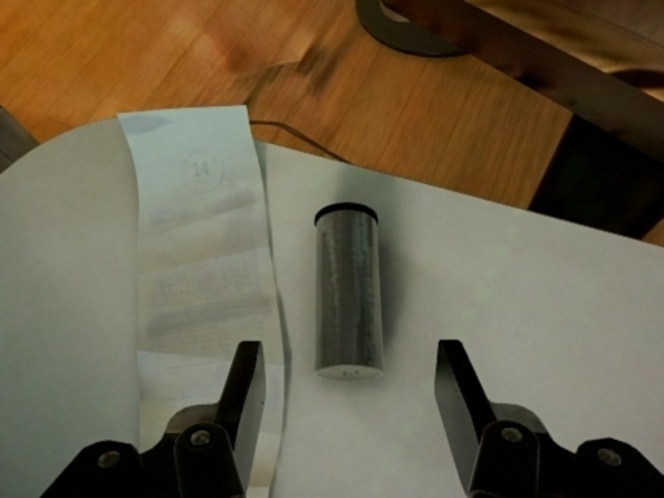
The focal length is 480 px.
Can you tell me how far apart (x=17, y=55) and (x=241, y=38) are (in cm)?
70.3

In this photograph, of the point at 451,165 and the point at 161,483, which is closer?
the point at 161,483

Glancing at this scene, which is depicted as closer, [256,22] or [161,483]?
[161,483]

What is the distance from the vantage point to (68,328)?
10.52 inches

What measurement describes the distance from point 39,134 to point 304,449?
1.41 metres

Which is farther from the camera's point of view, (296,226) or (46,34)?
(46,34)

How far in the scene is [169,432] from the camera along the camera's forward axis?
11.6cm

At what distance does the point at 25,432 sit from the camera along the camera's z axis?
24.3 cm

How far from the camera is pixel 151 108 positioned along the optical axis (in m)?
1.32

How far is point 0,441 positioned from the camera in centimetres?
24.2

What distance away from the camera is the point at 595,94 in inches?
13.61

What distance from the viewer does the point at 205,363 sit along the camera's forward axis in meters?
0.24

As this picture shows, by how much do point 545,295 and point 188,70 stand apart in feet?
4.41

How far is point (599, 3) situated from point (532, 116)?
940mm

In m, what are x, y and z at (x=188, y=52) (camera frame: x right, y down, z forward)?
(-0.415, -0.569, 1.400)

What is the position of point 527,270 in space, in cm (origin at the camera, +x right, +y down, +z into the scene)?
(10.1, 1.1, 25.1)

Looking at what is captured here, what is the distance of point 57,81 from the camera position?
1.41 meters

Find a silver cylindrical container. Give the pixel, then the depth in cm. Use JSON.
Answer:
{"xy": [337, 266], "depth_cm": 22.9}
